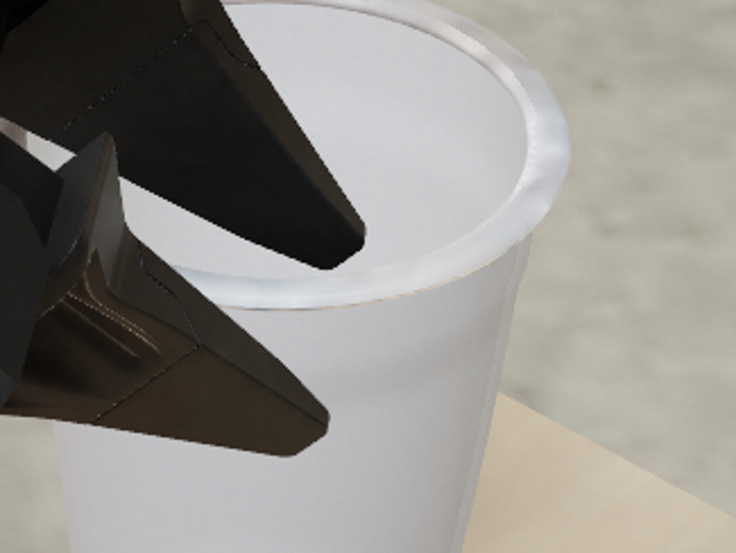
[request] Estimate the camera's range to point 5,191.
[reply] Around 64.5 cm.
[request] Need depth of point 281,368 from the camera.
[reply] Around 70.9 cm.
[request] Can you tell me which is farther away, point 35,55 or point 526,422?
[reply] Point 526,422.
